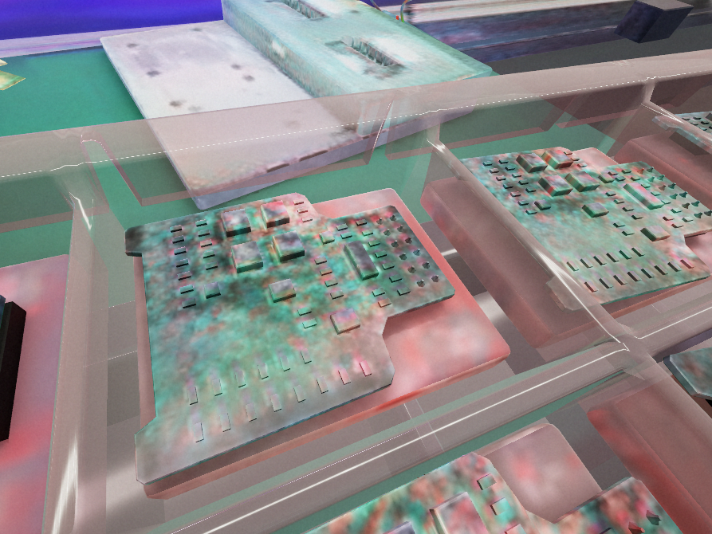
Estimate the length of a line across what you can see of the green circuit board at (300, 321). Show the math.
True size ≈ 6.5 cm
Endpoints: (150, 353), (455, 289)
Size in pixels = √((455 - 150)² + (353 - 289)²) = 312 px
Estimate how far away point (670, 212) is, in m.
0.096
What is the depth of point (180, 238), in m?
0.078
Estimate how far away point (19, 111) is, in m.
0.196
